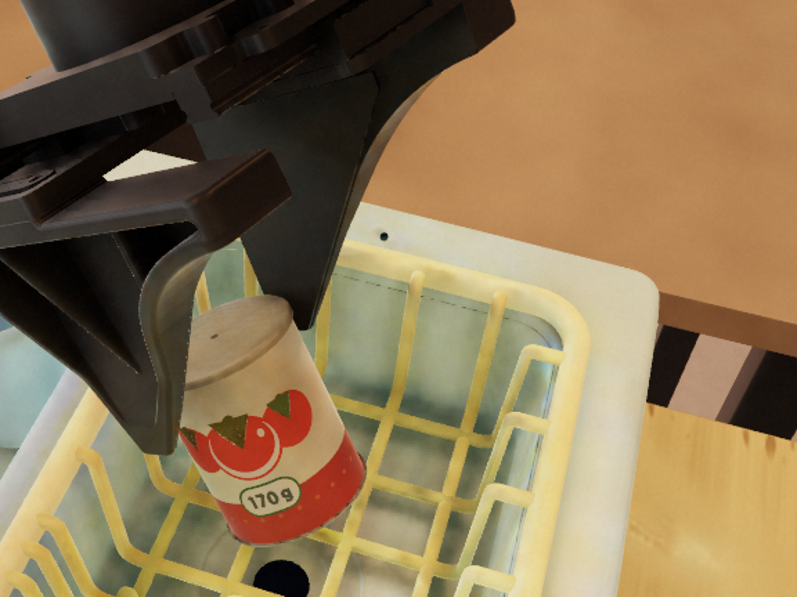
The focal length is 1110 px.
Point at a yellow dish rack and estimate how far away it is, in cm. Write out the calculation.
Location: (566, 398)
Endpoints: (433, 576), (467, 269)
Apparent size = sqrt((467 - 433)**2 + (576 - 269)**2) = 309 px
True size ~ 9.3 cm
Depth = focal length * true size / apparent size = 1110 * 9.3 / 309 = 33.4 cm
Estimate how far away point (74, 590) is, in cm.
32.2
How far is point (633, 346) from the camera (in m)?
0.332
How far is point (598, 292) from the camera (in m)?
0.347
